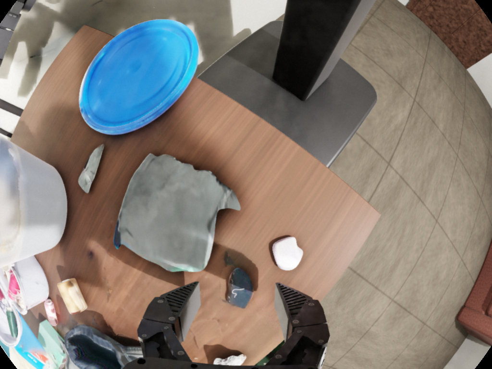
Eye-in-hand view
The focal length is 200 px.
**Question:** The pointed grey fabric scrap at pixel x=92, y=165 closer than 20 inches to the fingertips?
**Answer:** Yes

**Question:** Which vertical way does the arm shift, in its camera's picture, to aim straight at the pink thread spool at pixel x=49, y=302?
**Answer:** Down

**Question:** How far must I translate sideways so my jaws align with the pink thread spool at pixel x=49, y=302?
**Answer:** Left by 13.3 inches

